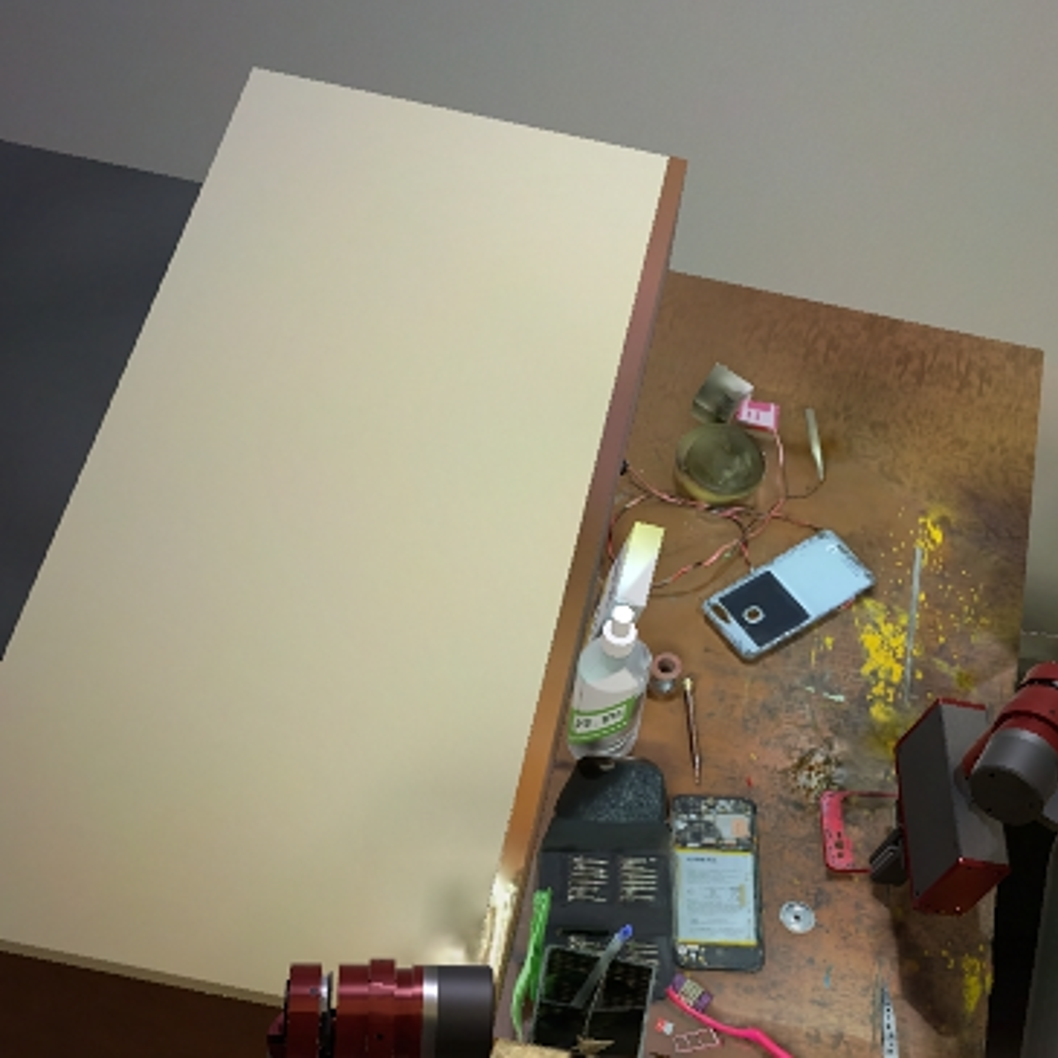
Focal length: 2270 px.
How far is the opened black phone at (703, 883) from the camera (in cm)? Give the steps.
True size ~ 7.2 cm
Opposite edges: (673, 884), (759, 883)
Size in pixels = sqrt((759 - 673)**2 + (884 - 883)**2) = 86 px
Distance from the camera = focal length * true size / size in pixels = 2270 * 7.2 / 86 = 190.0 cm
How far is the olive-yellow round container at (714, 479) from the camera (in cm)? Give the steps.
True size ~ 8.1 cm
Opposite edges: (676, 463), (764, 463)
Size in pixels = 764 - 676 = 88 px
Distance from the camera = focal length * true size / size in pixels = 2270 * 8.1 / 88 = 208.9 cm
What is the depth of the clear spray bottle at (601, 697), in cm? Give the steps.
True size ~ 5.7 cm
Opposite edges: (574, 693), (642, 704)
Size in pixels = sqrt((642 - 574)**2 + (704 - 693)**2) = 69 px
Distance from the camera = focal length * true size / size in pixels = 2270 * 5.7 / 69 = 187.5 cm
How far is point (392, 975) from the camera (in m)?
1.311
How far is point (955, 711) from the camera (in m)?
1.808
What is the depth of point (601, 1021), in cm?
170.4
